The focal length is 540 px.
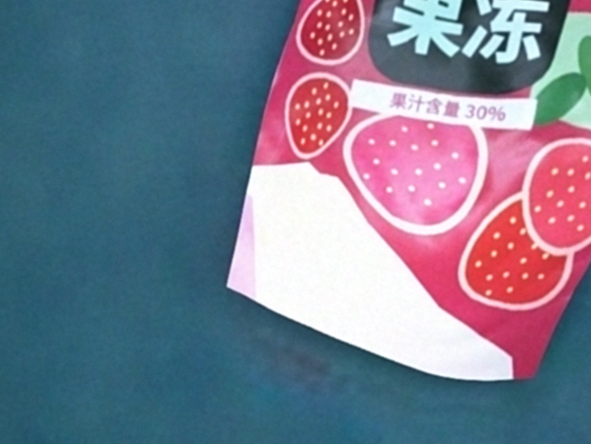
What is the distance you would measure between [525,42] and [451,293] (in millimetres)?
57

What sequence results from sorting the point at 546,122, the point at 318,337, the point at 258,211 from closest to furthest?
the point at 546,122 → the point at 258,211 → the point at 318,337

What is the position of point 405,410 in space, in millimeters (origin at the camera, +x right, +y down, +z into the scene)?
(33, 56, 160)

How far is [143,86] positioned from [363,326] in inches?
3.49

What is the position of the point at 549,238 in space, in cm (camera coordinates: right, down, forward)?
(5.5, 0.4, 11.3)

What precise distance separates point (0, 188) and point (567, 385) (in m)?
0.175

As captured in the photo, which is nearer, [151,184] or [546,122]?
[546,122]

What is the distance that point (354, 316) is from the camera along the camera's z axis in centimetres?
13.1

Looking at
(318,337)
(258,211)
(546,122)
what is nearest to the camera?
(546,122)

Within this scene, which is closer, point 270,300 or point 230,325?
point 270,300

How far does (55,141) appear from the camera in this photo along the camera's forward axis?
0.164m

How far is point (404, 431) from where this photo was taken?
162mm

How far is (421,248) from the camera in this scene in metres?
0.117

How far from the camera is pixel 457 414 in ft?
0.514

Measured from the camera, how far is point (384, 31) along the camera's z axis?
116 mm

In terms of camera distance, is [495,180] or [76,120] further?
[76,120]

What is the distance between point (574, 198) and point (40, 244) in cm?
15.0

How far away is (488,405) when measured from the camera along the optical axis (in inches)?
6.06

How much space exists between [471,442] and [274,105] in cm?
11.3

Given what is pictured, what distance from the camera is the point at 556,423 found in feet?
0.495

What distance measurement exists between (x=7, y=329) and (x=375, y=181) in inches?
5.22

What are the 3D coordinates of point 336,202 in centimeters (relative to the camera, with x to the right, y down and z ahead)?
(0.9, -0.4, 12.1)

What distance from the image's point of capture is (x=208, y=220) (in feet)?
0.523
